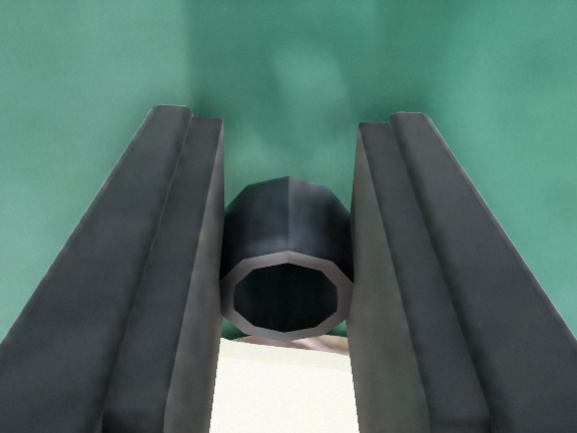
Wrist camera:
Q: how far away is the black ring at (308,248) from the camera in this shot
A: 6.7 cm
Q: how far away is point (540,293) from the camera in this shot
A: 4.4 cm
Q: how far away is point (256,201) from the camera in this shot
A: 7.2 cm
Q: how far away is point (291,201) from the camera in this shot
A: 7.1 cm
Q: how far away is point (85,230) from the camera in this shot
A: 4.9 cm
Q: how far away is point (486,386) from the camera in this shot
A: 3.7 cm
